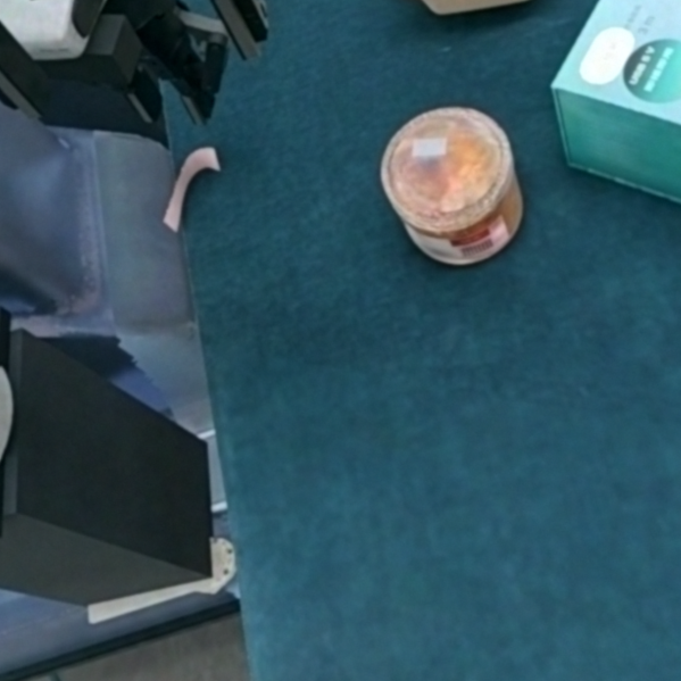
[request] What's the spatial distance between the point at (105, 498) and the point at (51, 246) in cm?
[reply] 23.3
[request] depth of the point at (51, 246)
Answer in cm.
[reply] 86.2
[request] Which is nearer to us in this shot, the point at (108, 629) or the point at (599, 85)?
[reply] point at (599, 85)
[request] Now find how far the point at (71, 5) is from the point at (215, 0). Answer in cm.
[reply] 15.0
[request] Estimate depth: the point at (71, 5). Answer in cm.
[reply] 45.6
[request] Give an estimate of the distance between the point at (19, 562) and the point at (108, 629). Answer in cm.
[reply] 40.4
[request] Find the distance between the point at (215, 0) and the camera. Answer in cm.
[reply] 33.9
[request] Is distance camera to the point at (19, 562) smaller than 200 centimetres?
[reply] yes
